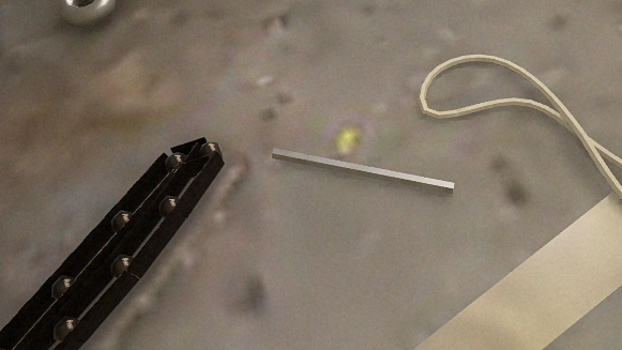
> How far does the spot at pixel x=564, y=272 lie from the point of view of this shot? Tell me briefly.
Somewhere near 11.0 centimeters.
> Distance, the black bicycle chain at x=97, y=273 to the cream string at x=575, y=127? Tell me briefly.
Roughly 12.3 centimeters in a straight line.
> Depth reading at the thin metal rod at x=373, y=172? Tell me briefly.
12.4 centimeters from the camera.
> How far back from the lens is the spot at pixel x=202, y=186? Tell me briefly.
Roughly 12.7 centimeters.
